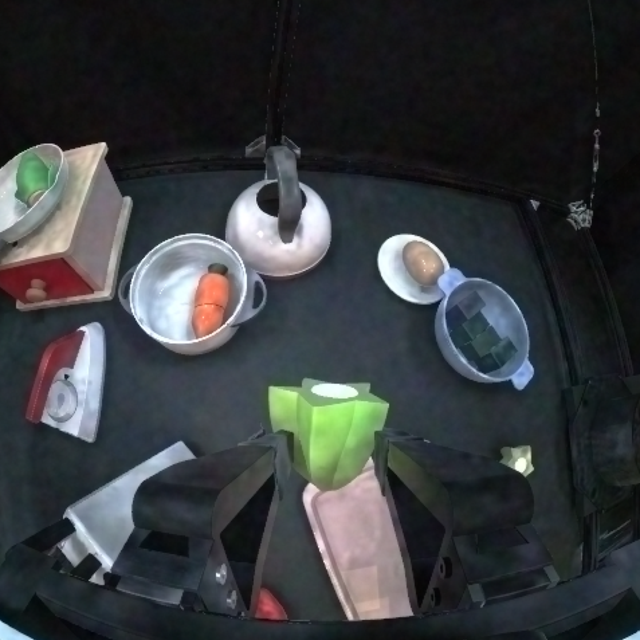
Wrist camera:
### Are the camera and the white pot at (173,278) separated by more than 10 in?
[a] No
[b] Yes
[b] Yes

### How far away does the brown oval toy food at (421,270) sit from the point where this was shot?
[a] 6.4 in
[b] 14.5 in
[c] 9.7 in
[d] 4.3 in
[b] 14.5 in

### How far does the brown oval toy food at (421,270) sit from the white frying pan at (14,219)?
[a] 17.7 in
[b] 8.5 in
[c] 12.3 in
[a] 17.7 in

